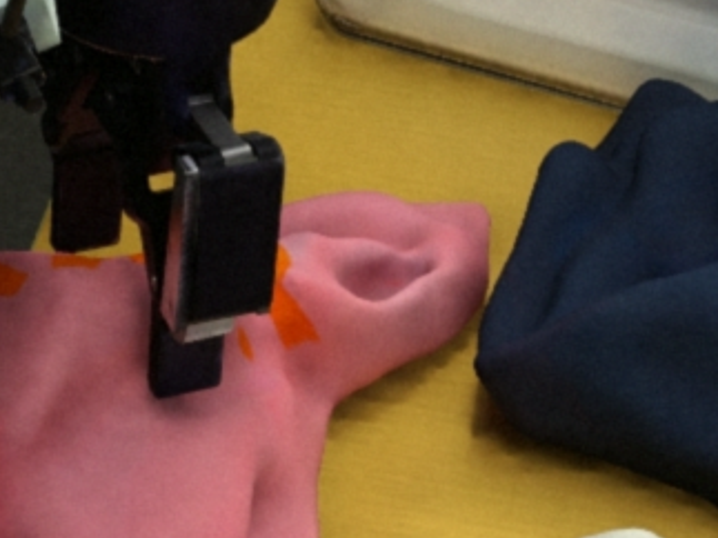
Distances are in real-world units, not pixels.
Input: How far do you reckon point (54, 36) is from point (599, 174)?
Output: ~1.0ft
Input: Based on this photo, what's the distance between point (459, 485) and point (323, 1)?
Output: ~0.8ft
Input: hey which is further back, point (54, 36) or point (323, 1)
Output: point (323, 1)
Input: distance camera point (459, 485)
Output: ~5.5ft
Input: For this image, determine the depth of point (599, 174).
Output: ~5.6ft
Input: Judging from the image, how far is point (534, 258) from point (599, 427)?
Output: ~0.2ft
